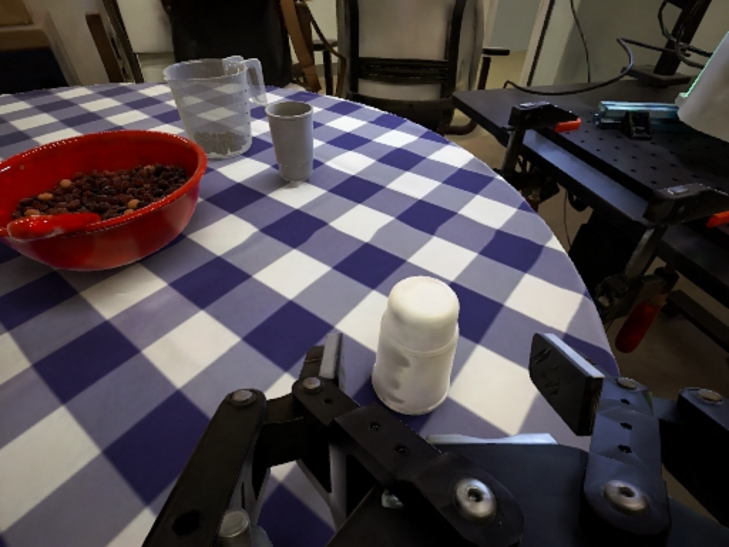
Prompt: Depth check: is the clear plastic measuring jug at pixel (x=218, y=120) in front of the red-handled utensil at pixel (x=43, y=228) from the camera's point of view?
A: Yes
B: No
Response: B

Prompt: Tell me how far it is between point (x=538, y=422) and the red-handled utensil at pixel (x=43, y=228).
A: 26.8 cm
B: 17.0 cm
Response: A

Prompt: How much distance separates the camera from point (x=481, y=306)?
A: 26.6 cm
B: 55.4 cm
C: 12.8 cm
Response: A

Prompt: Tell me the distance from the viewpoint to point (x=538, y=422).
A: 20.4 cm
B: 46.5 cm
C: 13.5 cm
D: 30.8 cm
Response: A

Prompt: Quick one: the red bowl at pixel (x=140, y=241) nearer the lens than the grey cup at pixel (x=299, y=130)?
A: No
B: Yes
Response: B

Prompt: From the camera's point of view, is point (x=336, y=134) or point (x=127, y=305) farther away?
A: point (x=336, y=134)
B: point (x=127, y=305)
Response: A

